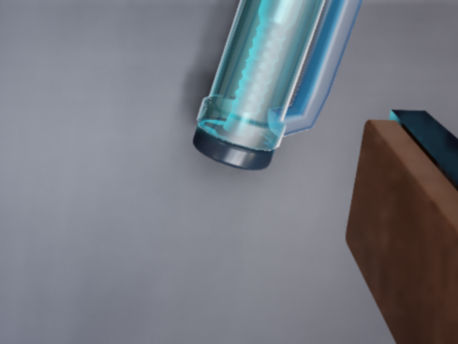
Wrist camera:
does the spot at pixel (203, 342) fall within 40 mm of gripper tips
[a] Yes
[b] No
b
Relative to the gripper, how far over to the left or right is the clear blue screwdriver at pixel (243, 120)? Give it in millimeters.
Right 15 mm.
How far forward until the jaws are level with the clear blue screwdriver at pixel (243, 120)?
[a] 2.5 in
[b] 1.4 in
b
